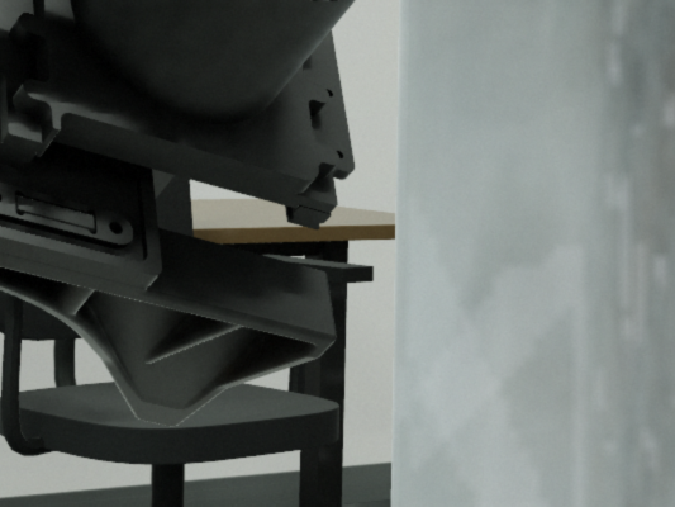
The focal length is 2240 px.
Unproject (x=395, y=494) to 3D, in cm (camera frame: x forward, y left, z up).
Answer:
(74.4, -1.9, -8.0)

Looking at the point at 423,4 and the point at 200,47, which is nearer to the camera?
the point at 200,47

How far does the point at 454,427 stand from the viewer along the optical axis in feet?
2.31

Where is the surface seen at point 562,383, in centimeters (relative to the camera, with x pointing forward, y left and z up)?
(64.1, -6.4, -3.7)

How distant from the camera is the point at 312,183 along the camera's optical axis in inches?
21.15

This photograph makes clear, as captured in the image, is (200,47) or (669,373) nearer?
(200,47)

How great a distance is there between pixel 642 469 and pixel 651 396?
0.02 metres

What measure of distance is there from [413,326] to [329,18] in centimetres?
23.7

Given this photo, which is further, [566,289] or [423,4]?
[423,4]

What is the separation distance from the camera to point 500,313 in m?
0.67

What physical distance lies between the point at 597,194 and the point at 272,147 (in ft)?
0.42

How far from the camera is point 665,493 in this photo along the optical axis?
2.027ft

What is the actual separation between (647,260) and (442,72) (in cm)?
12.0

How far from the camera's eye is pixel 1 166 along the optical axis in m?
0.50

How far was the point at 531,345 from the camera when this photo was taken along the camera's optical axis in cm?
65.7

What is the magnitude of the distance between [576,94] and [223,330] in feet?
0.48

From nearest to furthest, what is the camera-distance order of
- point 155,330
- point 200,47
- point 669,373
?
point 200,47
point 155,330
point 669,373

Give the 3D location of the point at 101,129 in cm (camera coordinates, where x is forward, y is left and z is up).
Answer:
(50.4, 5.3, 2.8)

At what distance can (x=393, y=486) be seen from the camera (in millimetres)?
747

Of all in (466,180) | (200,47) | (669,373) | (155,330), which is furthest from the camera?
(466,180)

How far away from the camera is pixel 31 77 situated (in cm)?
50.6

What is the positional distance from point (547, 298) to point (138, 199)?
167 millimetres

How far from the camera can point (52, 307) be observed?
52.0 cm
